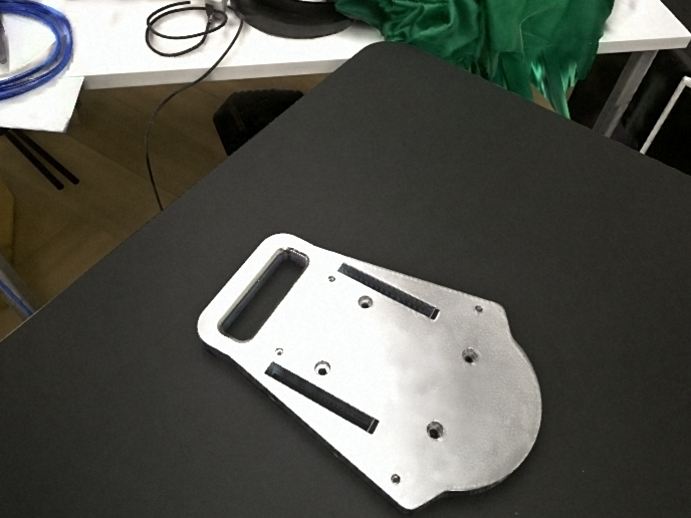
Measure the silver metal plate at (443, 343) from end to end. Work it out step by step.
Actual size ≈ 28.3 cm
Opposite edges: (258, 248), (518, 466)
Size in the image = √((518 − 258)² + (466 − 248)²) = 339 px
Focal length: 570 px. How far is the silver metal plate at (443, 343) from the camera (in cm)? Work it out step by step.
Depth = focal length × actual size ÷ size in the image = 570 × 28.3 ÷ 339 = 47.6 cm
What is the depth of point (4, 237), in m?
1.33
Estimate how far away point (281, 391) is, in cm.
43.7
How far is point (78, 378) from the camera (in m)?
0.45
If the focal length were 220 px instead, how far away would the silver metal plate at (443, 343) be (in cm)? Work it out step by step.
Depth = focal length × actual size ÷ size in the image = 220 × 28.3 ÷ 339 = 18.4 cm
